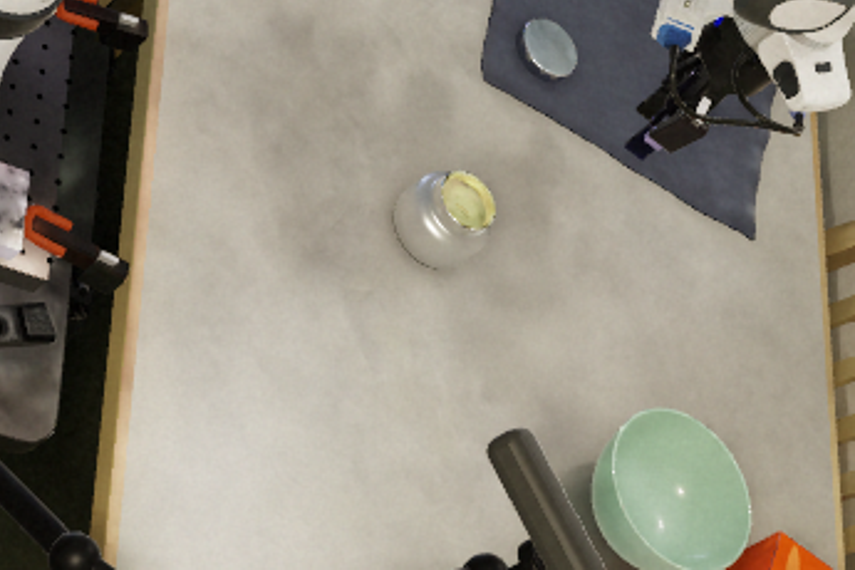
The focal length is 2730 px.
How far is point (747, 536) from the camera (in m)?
2.36
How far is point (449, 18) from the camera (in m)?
2.57
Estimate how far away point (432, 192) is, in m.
2.39
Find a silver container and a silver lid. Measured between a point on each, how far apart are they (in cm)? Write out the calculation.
Silver container: at (429, 206), depth ≈ 238.1 cm
Silver lid: at (534, 48), depth ≈ 258.5 cm
Offset across the image ≈ 18.7 cm
Depth offset = 258.5 − 238.1 = 20.4 cm
Total distance = √(offset across the image² + depth offset²) = √(18.7² + 20.4²) = 27.7 cm
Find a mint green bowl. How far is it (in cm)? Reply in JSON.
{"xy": [650, 514], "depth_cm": 241.1}
